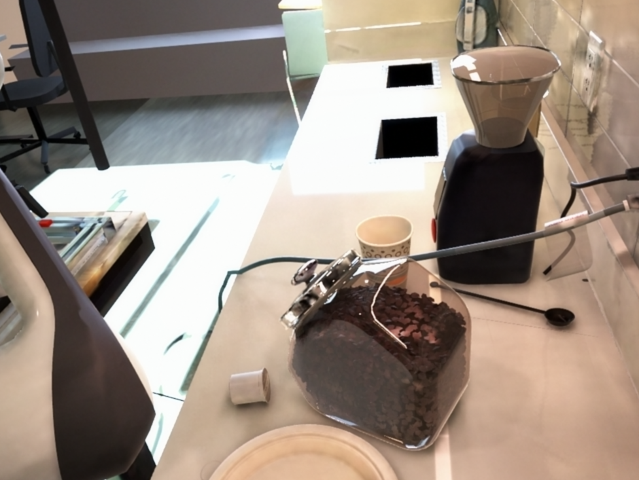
> Which is the more distant of the coffee jar near (x=394, y=359) and the black long spoon near (x=561, y=320)?
The black long spoon.
> I need to know which is nearer the camera, the grinder hopper near (x=530, y=65) or point (x=565, y=165).
The grinder hopper near (x=530, y=65).
> Which has the larger depth value, point (x=363, y=122) or point (x=517, y=195)?
Point (x=363, y=122).
> Measure the small white cup near (x=250, y=384) to point (x=331, y=126), straight line. In inches, please.
38.1 in.
